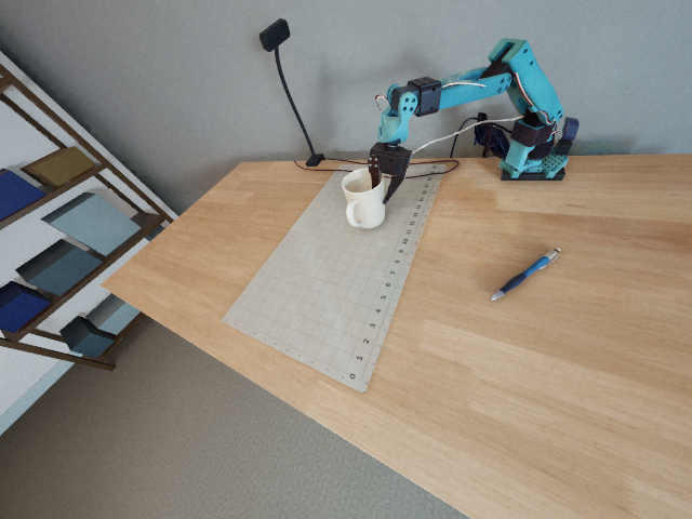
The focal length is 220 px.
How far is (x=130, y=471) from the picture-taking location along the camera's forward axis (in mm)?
1105

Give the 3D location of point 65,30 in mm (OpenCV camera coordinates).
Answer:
(-1155, -941, 901)

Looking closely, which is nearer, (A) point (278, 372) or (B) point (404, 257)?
(A) point (278, 372)

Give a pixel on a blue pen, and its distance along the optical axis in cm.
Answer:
[503,290], 31.2 cm

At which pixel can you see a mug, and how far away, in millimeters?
(359,198), 399 millimeters

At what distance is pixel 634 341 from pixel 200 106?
136.7 cm

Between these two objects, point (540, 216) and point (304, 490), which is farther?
point (304, 490)

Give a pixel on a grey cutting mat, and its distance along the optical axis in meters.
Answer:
(306, 311), 0.383 meters

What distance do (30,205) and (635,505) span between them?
2143 mm

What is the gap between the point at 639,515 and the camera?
0.599ft

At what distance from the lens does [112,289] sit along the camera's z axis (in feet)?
1.905

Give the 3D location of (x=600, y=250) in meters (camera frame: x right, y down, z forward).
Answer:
(0.375, -0.014, 0.323)

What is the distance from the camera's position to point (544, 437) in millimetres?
223

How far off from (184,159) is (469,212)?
5.063ft

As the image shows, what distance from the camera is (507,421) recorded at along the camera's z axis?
237 millimetres

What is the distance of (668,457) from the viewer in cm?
19.6

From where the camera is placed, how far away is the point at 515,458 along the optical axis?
21.9cm

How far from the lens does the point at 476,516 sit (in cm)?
20.3

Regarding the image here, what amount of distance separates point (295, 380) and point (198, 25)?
1.032m

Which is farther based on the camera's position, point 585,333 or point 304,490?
point 304,490
